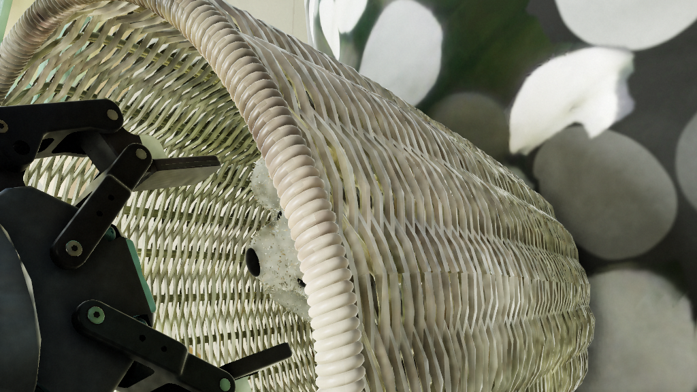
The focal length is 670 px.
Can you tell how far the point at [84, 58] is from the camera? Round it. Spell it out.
Thirty centimetres.
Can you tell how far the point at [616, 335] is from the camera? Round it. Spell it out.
Thirty-eight centimetres.
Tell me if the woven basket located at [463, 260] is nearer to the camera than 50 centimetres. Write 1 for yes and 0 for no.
1
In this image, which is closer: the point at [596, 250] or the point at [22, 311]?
The point at [22, 311].
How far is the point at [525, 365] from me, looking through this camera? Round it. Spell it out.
Twenty-seven centimetres.
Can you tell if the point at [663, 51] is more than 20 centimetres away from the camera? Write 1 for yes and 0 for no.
1
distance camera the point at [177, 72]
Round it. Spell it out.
Thirty-two centimetres.
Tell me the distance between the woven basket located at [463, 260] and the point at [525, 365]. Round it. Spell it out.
Seven centimetres.
